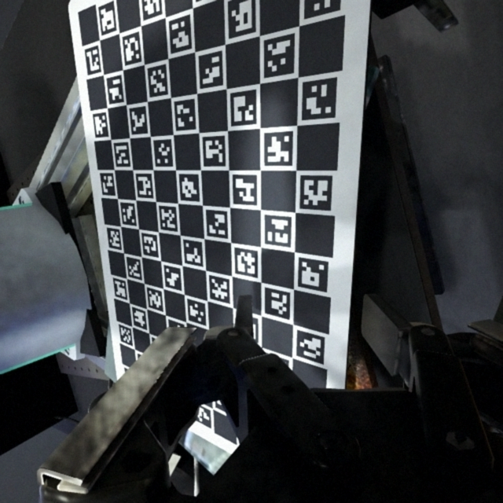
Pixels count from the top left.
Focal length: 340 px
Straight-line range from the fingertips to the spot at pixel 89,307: 23.8 cm.
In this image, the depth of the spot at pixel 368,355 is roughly 20.9 cm.
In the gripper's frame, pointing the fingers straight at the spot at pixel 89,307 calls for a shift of 17.8 cm to the left and 6.4 cm down.
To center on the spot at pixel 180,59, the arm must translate left.
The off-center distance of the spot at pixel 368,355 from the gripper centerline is 4.6 cm to the right.
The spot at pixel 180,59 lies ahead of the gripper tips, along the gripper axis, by 4.8 cm.
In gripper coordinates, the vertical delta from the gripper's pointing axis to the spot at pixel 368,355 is 4.5 cm down.
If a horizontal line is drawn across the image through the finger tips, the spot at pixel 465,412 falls below it.
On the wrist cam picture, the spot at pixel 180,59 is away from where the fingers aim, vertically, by 12.4 cm up.
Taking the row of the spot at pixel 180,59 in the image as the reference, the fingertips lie below it.
